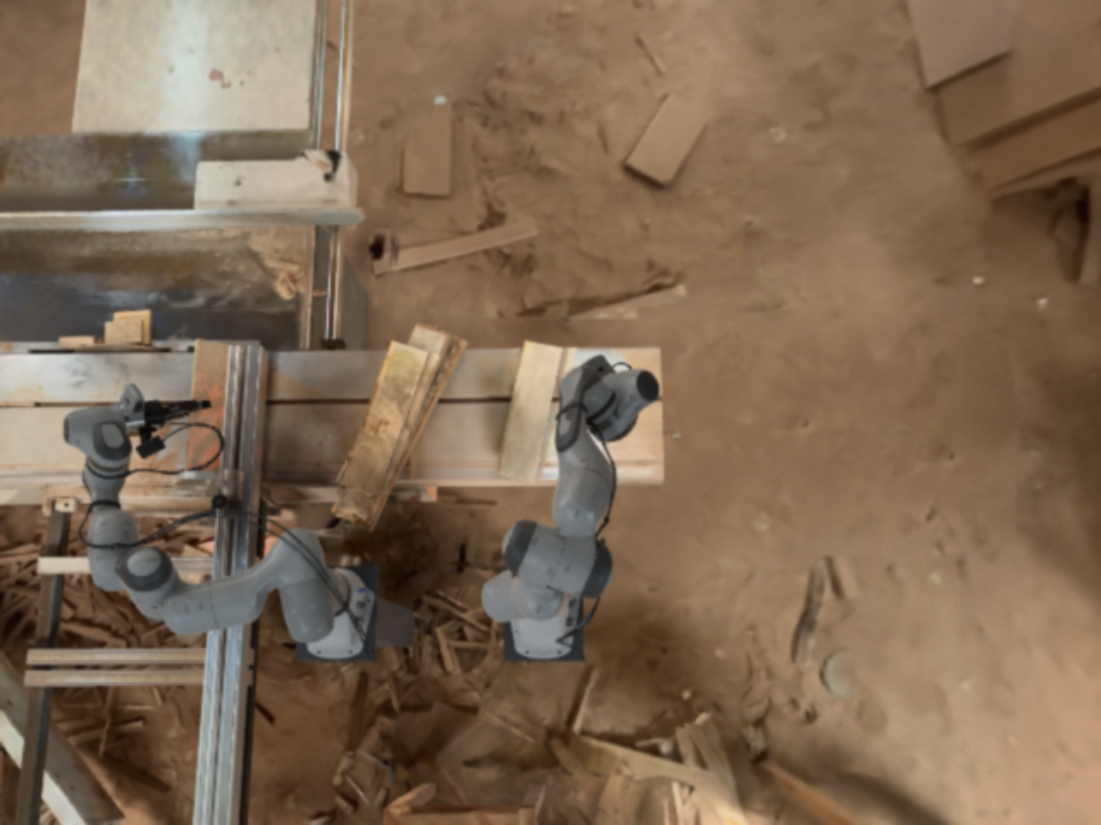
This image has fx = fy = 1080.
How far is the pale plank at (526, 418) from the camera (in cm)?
289.6
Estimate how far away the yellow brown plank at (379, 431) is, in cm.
270.4
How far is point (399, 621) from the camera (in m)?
3.313
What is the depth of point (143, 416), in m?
2.658
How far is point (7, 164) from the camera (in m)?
3.066
